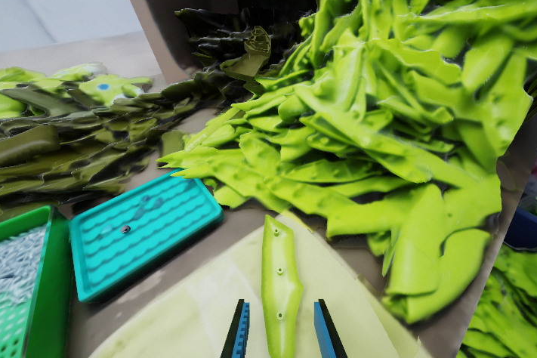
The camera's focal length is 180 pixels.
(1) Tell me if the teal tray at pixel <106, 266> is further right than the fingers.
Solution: No.
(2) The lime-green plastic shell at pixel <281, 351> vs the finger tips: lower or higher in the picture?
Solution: Lower.
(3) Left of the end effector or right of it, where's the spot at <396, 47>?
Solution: right
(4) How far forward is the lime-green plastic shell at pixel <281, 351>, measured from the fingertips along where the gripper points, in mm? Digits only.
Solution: 9
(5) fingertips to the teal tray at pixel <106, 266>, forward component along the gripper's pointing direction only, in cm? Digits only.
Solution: 4.7
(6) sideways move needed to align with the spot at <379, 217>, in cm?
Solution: 10.7 right
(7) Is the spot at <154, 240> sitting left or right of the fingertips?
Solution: left
